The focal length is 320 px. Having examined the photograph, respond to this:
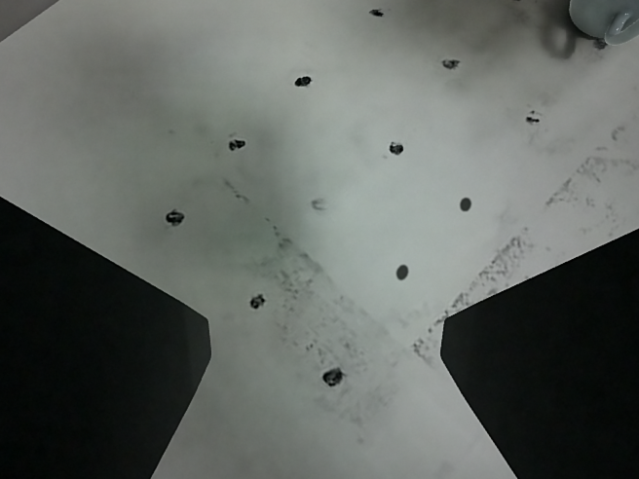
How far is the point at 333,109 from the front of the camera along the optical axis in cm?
22.8

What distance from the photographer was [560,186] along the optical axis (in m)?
0.221

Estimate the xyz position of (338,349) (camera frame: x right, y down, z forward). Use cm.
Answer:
(1.1, 6.5, 19.7)

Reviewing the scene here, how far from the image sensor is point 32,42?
233 mm

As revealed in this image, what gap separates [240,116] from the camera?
0.740 ft

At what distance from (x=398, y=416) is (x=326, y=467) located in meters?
0.049

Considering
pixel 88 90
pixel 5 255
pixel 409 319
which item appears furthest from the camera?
pixel 88 90

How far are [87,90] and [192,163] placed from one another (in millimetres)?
100

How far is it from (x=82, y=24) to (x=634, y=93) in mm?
416

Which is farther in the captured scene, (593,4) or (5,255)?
(593,4)

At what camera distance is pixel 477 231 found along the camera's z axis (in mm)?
213

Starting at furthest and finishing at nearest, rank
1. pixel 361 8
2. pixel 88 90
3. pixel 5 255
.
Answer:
1. pixel 361 8
2. pixel 88 90
3. pixel 5 255

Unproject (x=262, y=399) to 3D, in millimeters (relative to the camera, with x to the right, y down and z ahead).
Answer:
(-33, 92, 190)

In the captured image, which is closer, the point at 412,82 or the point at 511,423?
the point at 511,423

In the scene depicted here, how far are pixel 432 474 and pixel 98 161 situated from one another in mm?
283

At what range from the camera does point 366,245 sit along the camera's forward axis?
210 mm

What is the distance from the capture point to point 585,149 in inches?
8.95

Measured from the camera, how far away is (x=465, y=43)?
0.242m

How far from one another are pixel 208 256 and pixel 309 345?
84mm

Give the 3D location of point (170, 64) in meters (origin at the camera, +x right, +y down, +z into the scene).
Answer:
(-0.111, -0.131, 0.233)

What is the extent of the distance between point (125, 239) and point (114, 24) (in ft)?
0.564

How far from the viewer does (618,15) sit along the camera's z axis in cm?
21.3

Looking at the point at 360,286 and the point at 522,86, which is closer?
the point at 360,286
